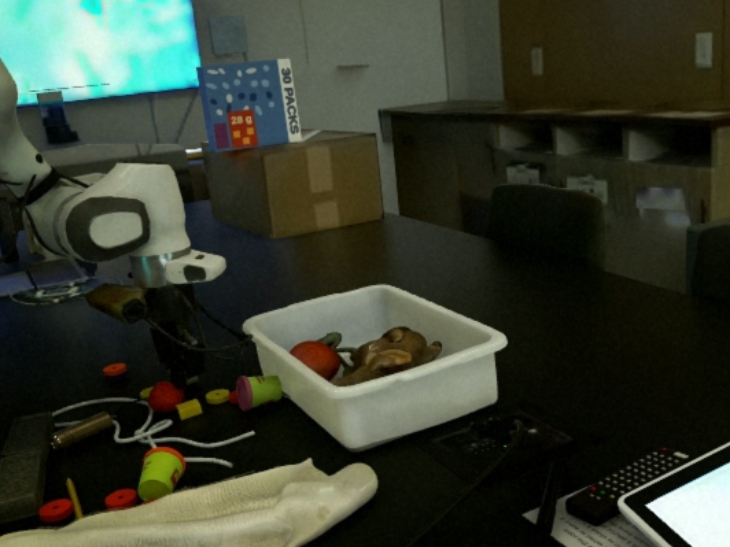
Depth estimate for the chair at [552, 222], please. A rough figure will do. 1.8 m
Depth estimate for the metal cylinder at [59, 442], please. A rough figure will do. 1.1 m
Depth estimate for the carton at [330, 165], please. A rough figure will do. 2.4 m
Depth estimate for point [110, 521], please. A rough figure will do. 0.8 m
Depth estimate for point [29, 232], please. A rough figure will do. 2.4 m
